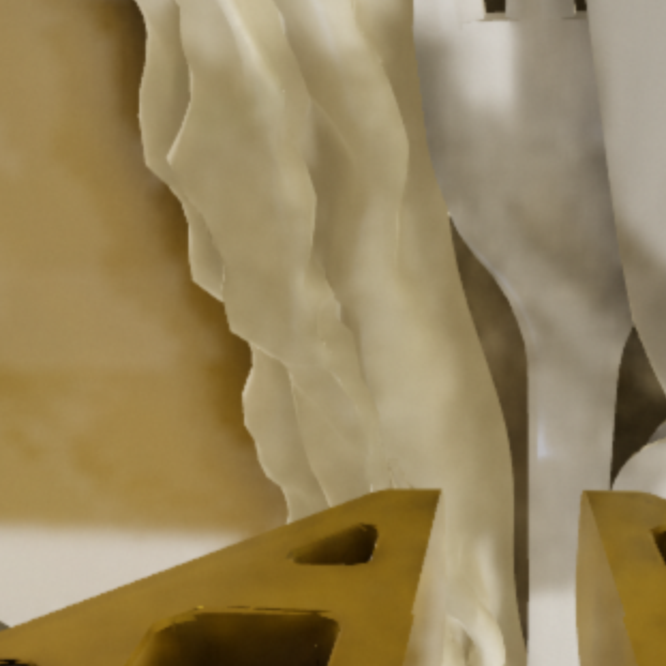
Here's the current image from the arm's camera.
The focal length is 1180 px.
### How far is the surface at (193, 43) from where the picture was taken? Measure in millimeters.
~80 millimeters

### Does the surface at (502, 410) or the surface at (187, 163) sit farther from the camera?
The surface at (502, 410)

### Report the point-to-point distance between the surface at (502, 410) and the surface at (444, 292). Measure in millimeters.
~17 millimeters

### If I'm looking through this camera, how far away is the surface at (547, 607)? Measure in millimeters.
~121 millimeters

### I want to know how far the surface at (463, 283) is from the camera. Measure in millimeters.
~103 millimeters

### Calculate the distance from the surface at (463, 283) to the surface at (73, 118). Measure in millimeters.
~36 millimeters

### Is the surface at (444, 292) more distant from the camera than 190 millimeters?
No

